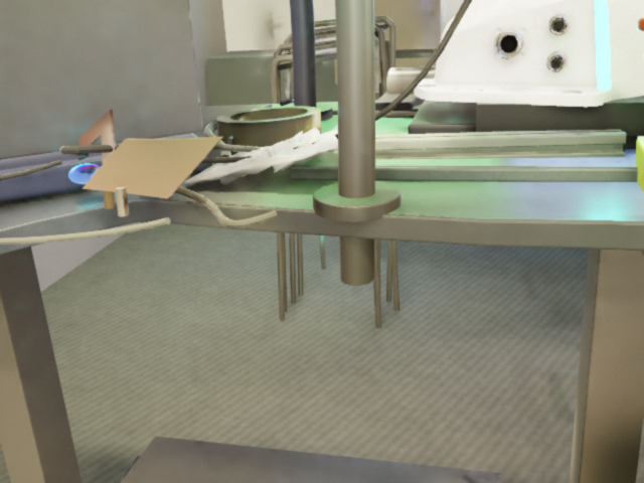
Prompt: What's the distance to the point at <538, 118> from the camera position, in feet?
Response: approximately 2.0 feet

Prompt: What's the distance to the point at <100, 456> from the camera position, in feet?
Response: approximately 5.2 feet

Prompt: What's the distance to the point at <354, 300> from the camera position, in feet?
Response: approximately 7.5 feet

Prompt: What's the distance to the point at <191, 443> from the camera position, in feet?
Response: approximately 4.1 feet

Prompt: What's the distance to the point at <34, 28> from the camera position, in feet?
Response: approximately 1.9 feet

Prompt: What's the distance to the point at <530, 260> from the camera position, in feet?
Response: approximately 8.3 feet

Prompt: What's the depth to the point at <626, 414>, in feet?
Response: approximately 2.5 feet

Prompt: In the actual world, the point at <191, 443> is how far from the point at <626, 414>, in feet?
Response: approximately 2.5 feet

